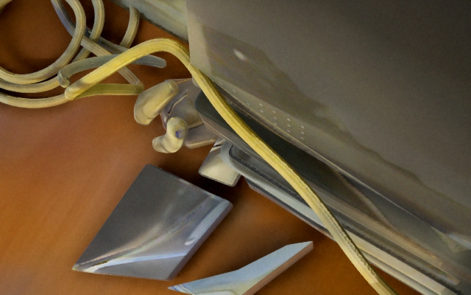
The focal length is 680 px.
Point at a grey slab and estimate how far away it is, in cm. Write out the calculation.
Pixel: (171, 224)
Edge pixels: (114, 209), (187, 261)
Size in pixels = √((187 − 114)² + (261 − 209)²) = 90 px
Actual size ≈ 5.6 cm
Depth = focal length × actual size ÷ size in pixels = 680 × 5.6 ÷ 90 = 42.3 cm
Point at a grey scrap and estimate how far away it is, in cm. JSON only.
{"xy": [274, 264], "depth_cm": 37.7}
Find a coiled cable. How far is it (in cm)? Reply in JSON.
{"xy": [137, 87], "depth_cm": 42.8}
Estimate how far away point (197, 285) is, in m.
0.371
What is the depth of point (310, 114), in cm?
31.6
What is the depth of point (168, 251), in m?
0.418
